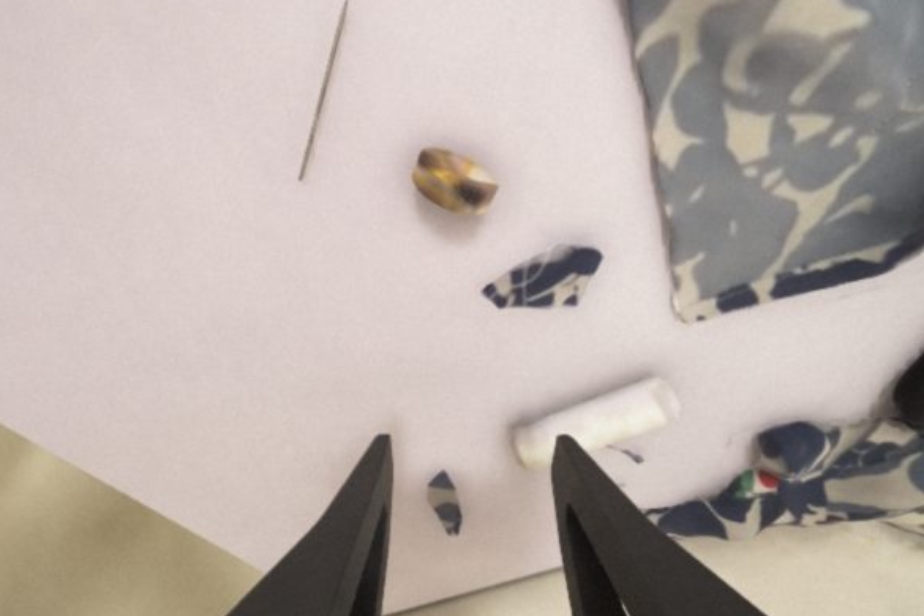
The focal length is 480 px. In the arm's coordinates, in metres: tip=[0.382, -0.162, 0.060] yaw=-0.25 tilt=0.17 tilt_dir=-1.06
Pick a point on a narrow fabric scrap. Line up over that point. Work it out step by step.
Narrow fabric scrap: pixel (446, 490)
Where the gripper would land: (451, 340)
Error right in the picture ≈ -0.001 m
Error up in the picture ≈ -0.084 m
Picture right, in the arm's axes = (cos(yaw), sin(yaw)) = (cos(-0.25), sin(-0.25)) = (0.969, -0.247)
Picture up, in the arm's axes = (-sin(yaw), cos(yaw)) = (0.247, 0.969)
Move = error right × picture right + error up × picture up = -0.001 × (0.969, -0.247) + (-0.084) × (0.247, 0.969) = (-0.022, -0.081) m
Goal = tip + move = (0.382, -0.162) + (-0.022, -0.081) = (0.360, -0.243) m
Length of the move = √((-0.022)² + (-0.081)²) = 0.084 m
Lined up to begin with (within 0.02 m)? 0.084 ≥ 0.02, so no
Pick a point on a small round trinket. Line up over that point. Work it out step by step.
Small round trinket: pixel (468, 191)
Where the gripper would land: (451, 340)
Error right in the picture ≈ 0.001 m
Error up in the picture ≈ 0.058 m
Picture right, in the arm's axes = (cos(yaw), sin(yaw)) = (cos(-0.25), sin(-0.25)) = (0.969, -0.247)
Picture up, in the arm's axes = (-sin(yaw), cos(yaw)) = (0.247, 0.969)
Move = error right × picture right + error up × picture up = 0.001 × (0.969, -0.247) + 0.058 × (0.247, 0.969) = (0.015, 0.056) m
Goal = tip + move = (0.382, -0.162) + (0.015, 0.056) = (0.397, -0.106) m
Length of the move = √(0.015² + 0.056²) = 0.058 m
Lined up to begin with (within 0.02 m)? 0.058 ≥ 0.02, so no
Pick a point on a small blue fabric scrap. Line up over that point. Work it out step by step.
Small blue fabric scrap: pixel (539, 289)
Where the gripper would land: (451, 340)
Error right in the picture ≈ 0.024 m
Error up in the picture ≈ 0.019 m
Picture right, in the arm's axes = (cos(yaw), sin(yaw)) = (cos(-0.25), sin(-0.25)) = (0.969, -0.247)
Picture up, in the arm's axes = (-sin(yaw), cos(yaw)) = (0.247, 0.969)
Move = error right × picture right + error up × picture up = 0.024 × (0.969, -0.247) + 0.019 × (0.247, 0.969) = (0.028, 0.012) m
Goal = tip + move = (0.382, -0.162) + (0.028, 0.012) = (0.410, -0.150) m
Length of the move = √(0.028² + 0.012²) = 0.030 m
Lined up to begin with (within 0.02 m)? 0.030 ≥ 0.02, so no
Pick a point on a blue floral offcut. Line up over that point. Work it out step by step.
Blue floral offcut: pixel (861, 488)
Where the gripper would land: (451, 340)
Error right in the picture ≈ 0.178 m
Error up in the picture ≈ -0.090 m
Picture right, in the arm's axes = (cos(yaw), sin(yaw)) = (cos(-0.25), sin(-0.25)) = (0.969, -0.247)
Picture up, in the arm's axes = (-sin(yaw), cos(yaw)) = (0.247, 0.969)
Move = error right × picture right + error up × picture up = 0.178 × (0.969, -0.247) + (-0.090) × (0.247, 0.969) = (0.150, -0.131) m
Goal = tip + move = (0.382, -0.162) + (0.150, -0.131) = (0.532, -0.293) m
Length of the move = √(0.150² + (-0.131)²) = 0.199 m
Lined up to begin with (within 0.02 m)? 0.199 ≥ 0.02, so no
